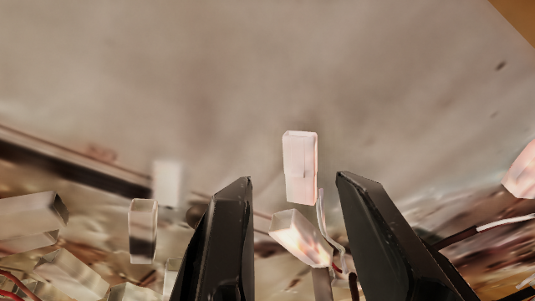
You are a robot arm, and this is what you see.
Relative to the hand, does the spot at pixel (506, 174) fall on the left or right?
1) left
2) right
2
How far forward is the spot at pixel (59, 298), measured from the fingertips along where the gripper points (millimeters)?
5 mm
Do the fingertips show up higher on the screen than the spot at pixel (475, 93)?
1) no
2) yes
1
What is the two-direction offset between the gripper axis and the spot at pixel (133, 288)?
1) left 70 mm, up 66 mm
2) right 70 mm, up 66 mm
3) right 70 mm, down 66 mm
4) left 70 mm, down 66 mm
4
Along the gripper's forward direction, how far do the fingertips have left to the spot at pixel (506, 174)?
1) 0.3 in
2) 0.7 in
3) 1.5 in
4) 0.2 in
2
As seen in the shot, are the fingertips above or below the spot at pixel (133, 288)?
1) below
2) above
2
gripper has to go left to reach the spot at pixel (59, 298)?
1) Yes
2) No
1
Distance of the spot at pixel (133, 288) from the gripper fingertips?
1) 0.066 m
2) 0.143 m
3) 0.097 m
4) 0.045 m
3
